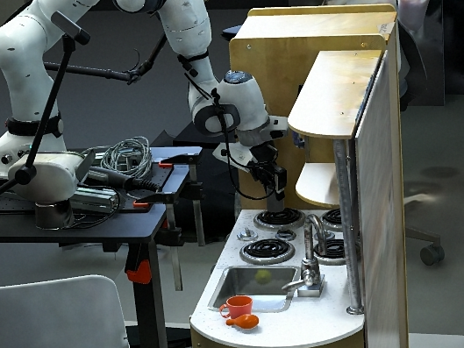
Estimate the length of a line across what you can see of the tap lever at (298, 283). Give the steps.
Physical size ≈ 7.4 cm
Opposite edges: (286, 291), (314, 275)
Size in the image = √((314 - 286)² + (291 - 275)²) = 32 px
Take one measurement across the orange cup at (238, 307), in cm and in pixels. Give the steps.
Physical size ≈ 6.9 cm
Opposite edges: (220, 307), (251, 307)
Size in the image = 251 - 220 = 31 px
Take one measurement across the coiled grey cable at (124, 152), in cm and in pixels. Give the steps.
Physical size ≈ 11.5 cm
Opposite edges: (109, 148), (151, 161)
Size in the image = √((151 - 109)² + (161 - 148)²) = 44 px
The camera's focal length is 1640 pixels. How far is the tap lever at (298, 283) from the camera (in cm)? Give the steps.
Distance = focal length × physical size / size in the image = 1640 × 7.4 / 32 = 379.2 cm
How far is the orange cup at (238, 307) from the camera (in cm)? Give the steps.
Distance = focal length × physical size / size in the image = 1640 × 6.9 / 31 = 365.0 cm
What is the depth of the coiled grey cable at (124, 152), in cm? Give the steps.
Distance = focal length × physical size / size in the image = 1640 × 11.5 / 44 = 428.6 cm
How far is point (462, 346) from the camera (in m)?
4.625
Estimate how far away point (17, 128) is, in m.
3.964
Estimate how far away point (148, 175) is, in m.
4.049
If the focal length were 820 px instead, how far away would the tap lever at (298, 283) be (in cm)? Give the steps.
Distance = focal length × physical size / size in the image = 820 × 7.4 / 32 = 189.6 cm
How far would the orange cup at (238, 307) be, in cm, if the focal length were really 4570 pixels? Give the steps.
Distance = focal length × physical size / size in the image = 4570 × 6.9 / 31 = 1017.2 cm
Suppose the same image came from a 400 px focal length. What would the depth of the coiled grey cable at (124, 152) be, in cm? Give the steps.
Distance = focal length × physical size / size in the image = 400 × 11.5 / 44 = 104.5 cm
